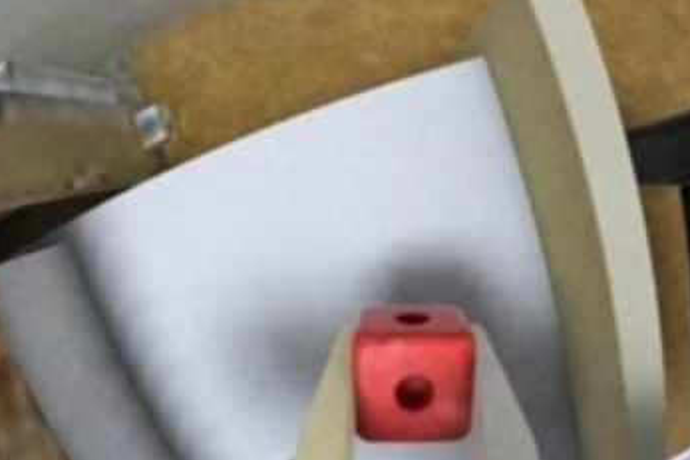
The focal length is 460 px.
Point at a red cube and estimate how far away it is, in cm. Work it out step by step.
Position in the image: (392, 379)
Edges: (354, 374), (474, 374)
Apparent size = 474 - 354 = 120 px
True size: about 3.4 cm
Depth = focal length * true size / apparent size = 460 * 3.4 / 120 = 13.0 cm
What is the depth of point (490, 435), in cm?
10.8
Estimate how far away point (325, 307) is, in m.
0.200
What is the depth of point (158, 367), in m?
0.206
